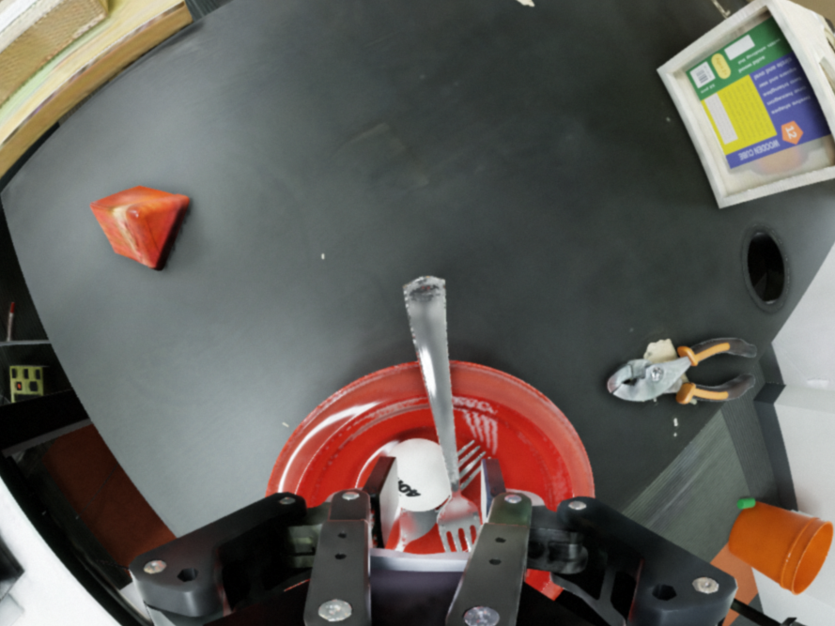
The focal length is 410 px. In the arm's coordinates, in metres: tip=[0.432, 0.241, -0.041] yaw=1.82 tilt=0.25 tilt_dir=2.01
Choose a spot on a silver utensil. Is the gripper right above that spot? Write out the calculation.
Silver utensil: at (432, 358)
Spot straight below the gripper: (423, 451)
Offset right in the image ≈ 0.001 m
Offset up in the image ≈ 0.049 m
Image right, in the arm's axes = (cos(yaw), sin(yaw)) = (cos(1.82), sin(1.82)) = (-0.247, 0.969)
Image up, in the arm's axes = (-sin(yaw), cos(yaw)) = (-0.969, -0.247)
Move = offset right × image right + offset up × image up = 0.001 × (-0.247, 0.969) + 0.049 × (-0.969, -0.247) = (-0.048, -0.011) m
New position = tip + move = (0.432, 0.241) + (-0.048, -0.011) = (0.384, 0.230) m
Length of the move = √((-0.048)² + (-0.011)²) = 0.049 m
Lined up (within 0.02 m)? 0.049 ≥ 0.02, so no
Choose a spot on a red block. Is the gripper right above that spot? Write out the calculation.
Red block: at (153, 228)
Spot straight below the gripper: (423, 451)
Offset right in the image ≈ -0.151 m
Offset up in the image ≈ 0.120 m
Image right, in the arm's axes = (cos(yaw), sin(yaw)) = (cos(1.82), sin(1.82)) = (-0.247, 0.969)
Image up, in the arm's axes = (-sin(yaw), cos(yaw)) = (-0.969, -0.247)
Move = offset right × image right + offset up × image up = -0.151 × (-0.247, 0.969) + 0.120 × (-0.969, -0.247) = (-0.079, -0.176) m
New position = tip + move = (0.432, 0.241) + (-0.079, -0.176) = (0.353, 0.065) m
Length of the move = √((-0.079)² + (-0.176)²) = 0.193 m
Lined up (within 0.02 m)? 0.193 ≥ 0.02, so no
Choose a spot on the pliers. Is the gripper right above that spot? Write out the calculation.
Pliers: at (664, 374)
Spot straight below the gripper: (423, 451)
Offset right in the image ≈ 0.179 m
Offset up in the image ≈ 0.030 m
Image right, in the arm's axes = (cos(yaw), sin(yaw)) = (cos(1.82), sin(1.82)) = (-0.247, 0.969)
Image up, in the arm's axes = (-sin(yaw), cos(yaw)) = (-0.969, -0.247)
Move = offset right × image right + offset up × image up = 0.179 × (-0.247, 0.969) + 0.030 × (-0.969, -0.247) = (-0.073, 0.166) m
New position = tip + move = (0.432, 0.241) + (-0.073, 0.166) = (0.359, 0.407) m
Length of the move = √((-0.073)² + 0.166²) = 0.181 m
Lined up (within 0.02 m)? 0.181 ≥ 0.02, so no
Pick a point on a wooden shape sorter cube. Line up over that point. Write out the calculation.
Wooden shape sorter cube: at (808, 104)
Spot straight below the gripper: (423, 451)
Offset right in the image ≈ 0.250 m
Offset up in the image ≈ 0.223 m
Image right, in the arm's axes = (cos(yaw), sin(yaw)) = (cos(1.82), sin(1.82)) = (-0.247, 0.969)
Image up, in the arm's axes = (-sin(yaw), cos(yaw)) = (-0.969, -0.247)
Move = offset right × image right + offset up × image up = 0.250 × (-0.247, 0.969) + 0.223 × (-0.969, -0.247) = (-0.278, 0.187) m
New position = tip + move = (0.432, 0.241) + (-0.278, 0.187) = (0.154, 0.428) m
Length of the move = √((-0.278)² + 0.187²) = 0.335 m
Lined up already (within 0.02 m)? 0.335 ≥ 0.02, so no
